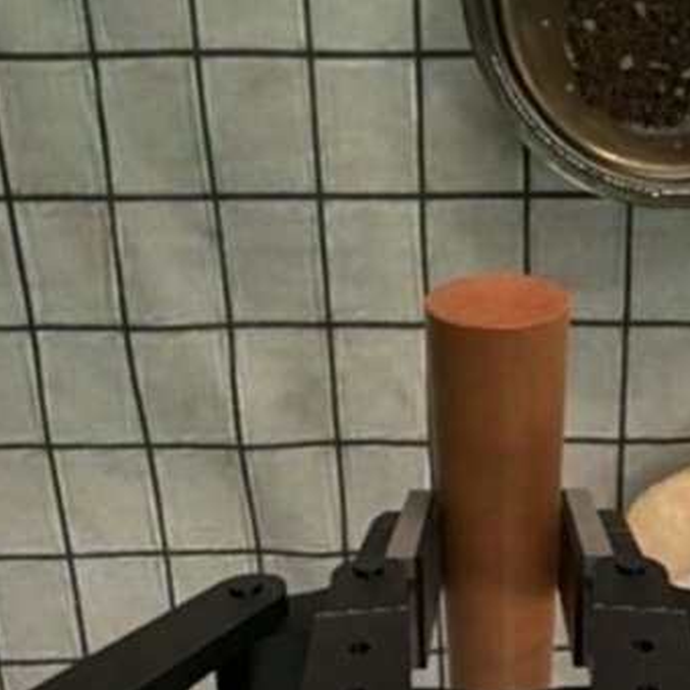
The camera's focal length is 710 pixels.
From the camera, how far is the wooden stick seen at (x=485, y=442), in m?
0.123m

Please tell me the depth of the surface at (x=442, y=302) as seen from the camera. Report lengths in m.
0.125m

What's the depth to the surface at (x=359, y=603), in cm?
10.4cm

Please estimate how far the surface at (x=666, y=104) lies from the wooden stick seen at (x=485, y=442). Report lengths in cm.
17.6cm

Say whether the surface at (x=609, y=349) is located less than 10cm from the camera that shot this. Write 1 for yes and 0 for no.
0

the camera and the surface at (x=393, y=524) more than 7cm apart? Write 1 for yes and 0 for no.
1

